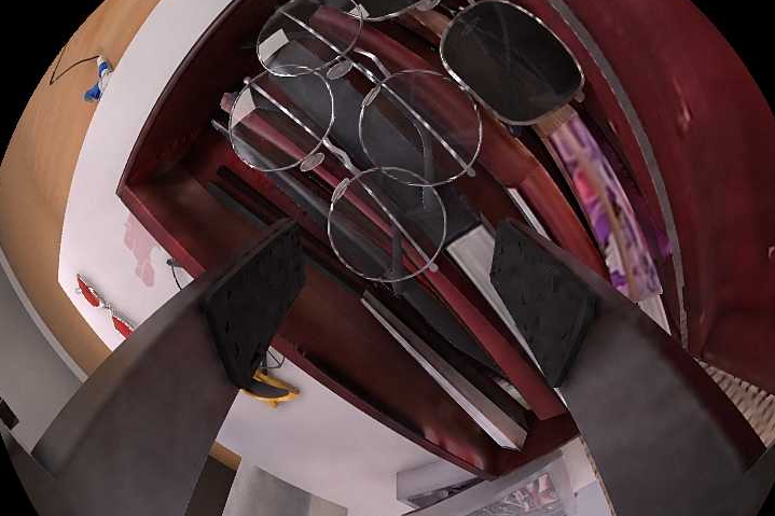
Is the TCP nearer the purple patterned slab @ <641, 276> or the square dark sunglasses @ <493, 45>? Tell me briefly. the square dark sunglasses
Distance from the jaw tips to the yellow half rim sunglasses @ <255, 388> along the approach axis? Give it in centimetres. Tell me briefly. Estimated 7.5 centimeters.
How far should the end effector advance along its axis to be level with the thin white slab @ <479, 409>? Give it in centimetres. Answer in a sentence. It's 4.8 centimeters.
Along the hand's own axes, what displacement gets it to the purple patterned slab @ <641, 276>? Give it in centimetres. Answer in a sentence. Measured from the fingertips in the tool frame, the purple patterned slab @ <641, 276> lies 13.1 centimeters right, 1.5 centimeters down and 1.9 centimeters forward.
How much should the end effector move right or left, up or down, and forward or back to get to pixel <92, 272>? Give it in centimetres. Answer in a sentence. It needs 32.8 centimeters left, 3.4 centimeters down and 8.8 centimeters forward.
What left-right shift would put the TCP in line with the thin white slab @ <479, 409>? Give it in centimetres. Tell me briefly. Best guess: 6.2 centimeters right.
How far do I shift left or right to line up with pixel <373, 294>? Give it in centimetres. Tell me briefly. Estimate: 1.6 centimeters left.
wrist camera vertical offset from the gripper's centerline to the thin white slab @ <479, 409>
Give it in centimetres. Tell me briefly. A correction of 14.2 centimeters down.
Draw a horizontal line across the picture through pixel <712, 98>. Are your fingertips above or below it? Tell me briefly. The fingertips appear below pixel <712, 98> in the picture.
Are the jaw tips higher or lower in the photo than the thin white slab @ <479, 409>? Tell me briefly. The jaw tips are higher in the photo.
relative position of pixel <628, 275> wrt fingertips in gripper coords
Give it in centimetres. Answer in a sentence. Pixel <628, 275> is 12.5 centimeters right, 1.7 centimeters down and 2.4 centimeters forward.
